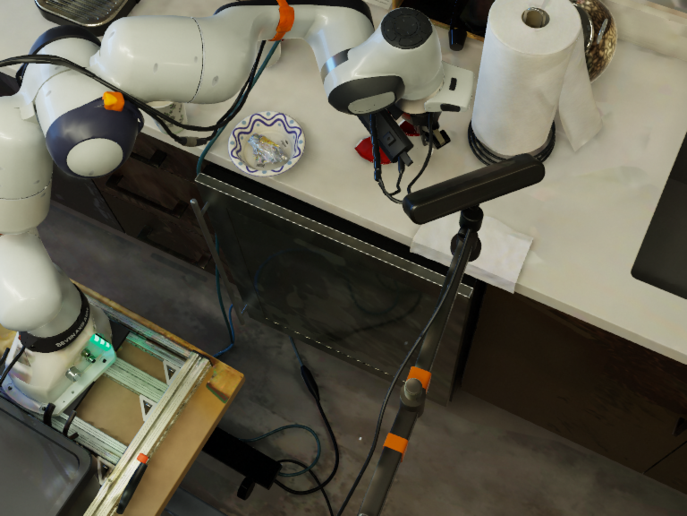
**how far behind the spot at pixel <77, 77>, depth-wise, is the spot at pixel <166, 267> in m?**
about 1.48 metres

**Measure how far the patterned bowl at <284, 127> and the crumpled wrapper at <273, 155> are from each other. [m]**
about 0.07 metres

**The spot at pixel <198, 414> is how far from the spot at pixel <311, 353> in m?**
about 0.85 metres

**Give me the depth of the patterned bowl at <284, 127>. [m]**
about 1.64 metres

